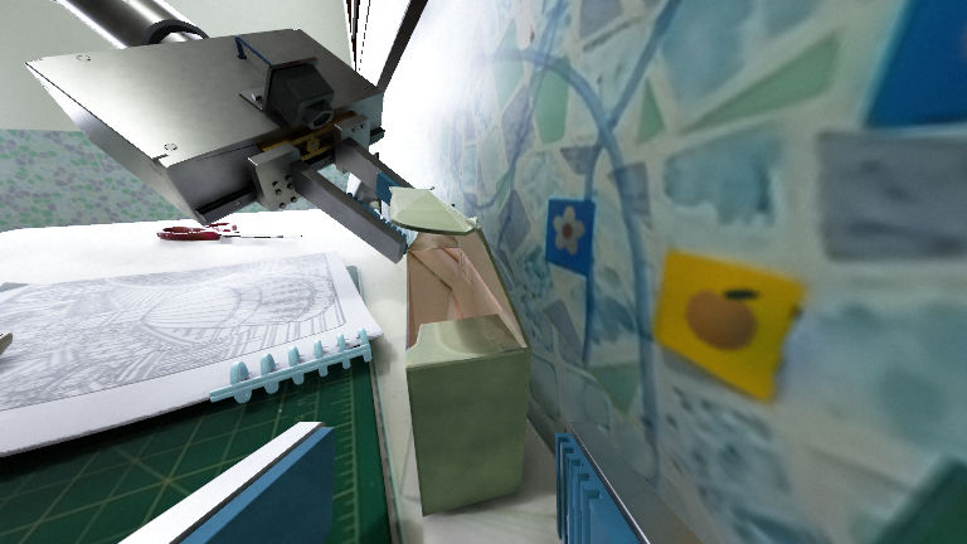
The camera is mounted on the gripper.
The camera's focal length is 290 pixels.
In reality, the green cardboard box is 0.029 m wide.
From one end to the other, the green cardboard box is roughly 0.083 m.
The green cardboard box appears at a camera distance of 0.161 m.
